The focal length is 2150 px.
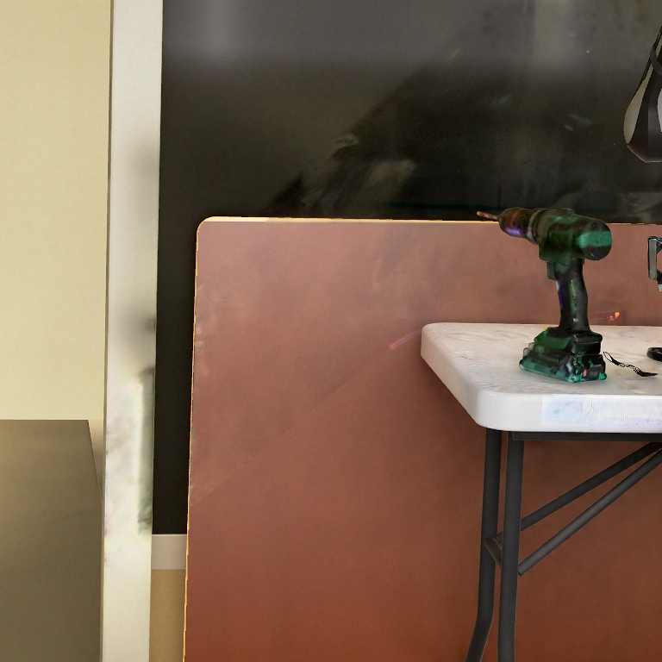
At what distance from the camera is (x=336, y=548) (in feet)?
11.20

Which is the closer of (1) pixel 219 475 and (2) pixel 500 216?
(2) pixel 500 216

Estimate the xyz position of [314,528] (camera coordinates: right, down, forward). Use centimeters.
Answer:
(-2.7, 31.4, 340.6)

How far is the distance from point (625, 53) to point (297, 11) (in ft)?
1.75

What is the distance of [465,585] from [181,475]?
488mm

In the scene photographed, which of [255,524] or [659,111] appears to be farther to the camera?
[255,524]

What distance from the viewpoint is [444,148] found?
3.42 meters

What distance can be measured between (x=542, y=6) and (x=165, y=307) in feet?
2.51

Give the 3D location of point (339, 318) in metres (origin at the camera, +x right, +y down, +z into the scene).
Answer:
(0.013, -0.020, 3.399)

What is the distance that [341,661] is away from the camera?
3.42 meters

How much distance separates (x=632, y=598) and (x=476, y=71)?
0.89 meters

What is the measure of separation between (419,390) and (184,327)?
0.39 meters

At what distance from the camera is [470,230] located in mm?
3425

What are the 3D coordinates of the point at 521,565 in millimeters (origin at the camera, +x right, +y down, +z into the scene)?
(273, 336, 3074)

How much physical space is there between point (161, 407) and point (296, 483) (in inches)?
9.70

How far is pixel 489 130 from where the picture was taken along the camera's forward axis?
3.42 metres

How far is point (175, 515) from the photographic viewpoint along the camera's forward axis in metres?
3.45

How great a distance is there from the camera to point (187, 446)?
11.274 ft

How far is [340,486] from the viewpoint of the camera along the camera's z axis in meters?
3.41

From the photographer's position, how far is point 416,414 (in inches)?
134.77
